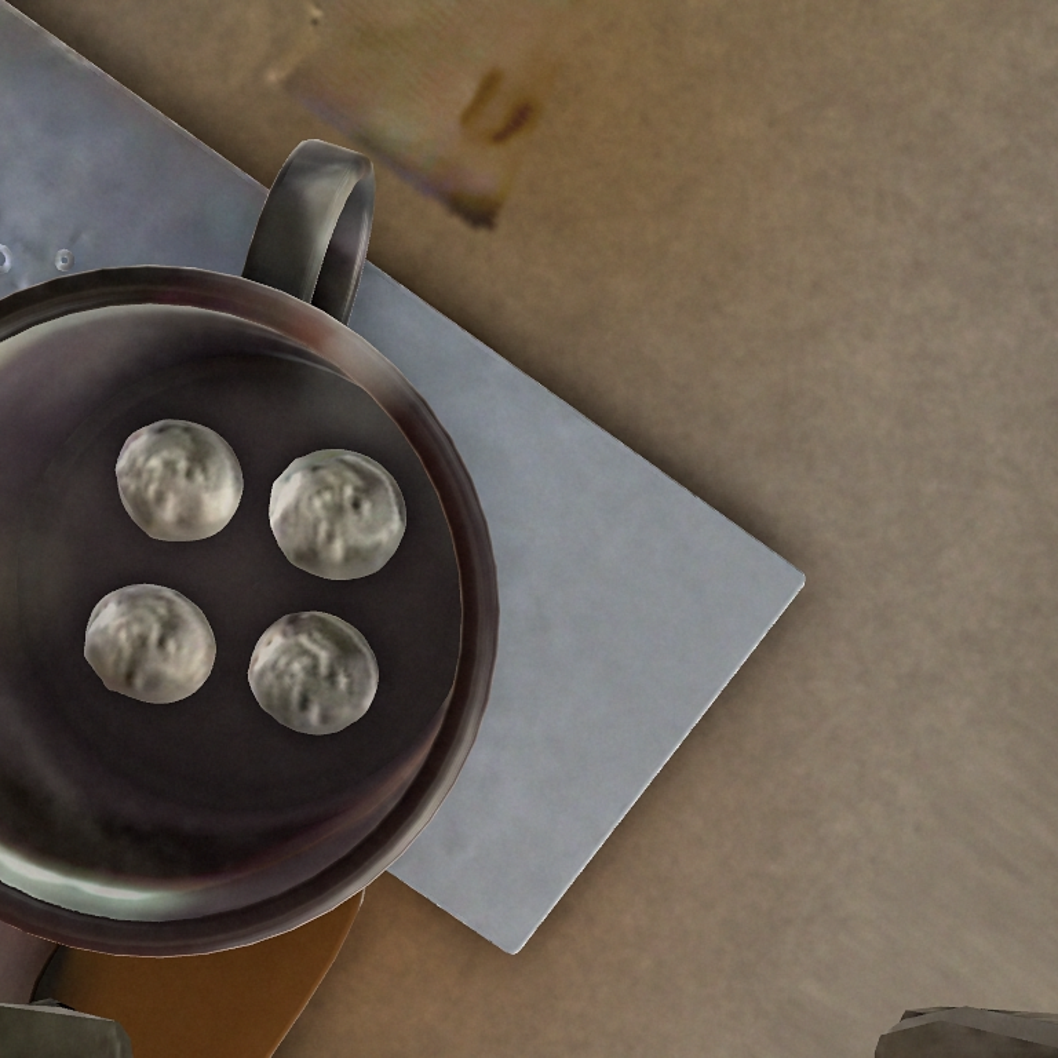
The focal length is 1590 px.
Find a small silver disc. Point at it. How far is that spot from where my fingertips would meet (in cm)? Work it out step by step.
Where the fingertips would meet: pixel (487, 994), depth ≈ 10.4 cm
Small silver disc: pixel (310, 502), depth ≈ 23.8 cm
Ahead = object depth - fingertip depth = 23.8 - 10.4 = 13.4 cm
Right of the fingertips ≈ -3.5 cm
Down from the fingertips ≈ -3.4 cm
Straight-line distance = √(ahead² + right² + down²) = √(13.4² + (-3.5)² + (-3.4)²) = 14.3 cm
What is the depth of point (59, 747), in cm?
23.6
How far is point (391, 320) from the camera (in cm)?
25.0
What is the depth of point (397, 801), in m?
0.20
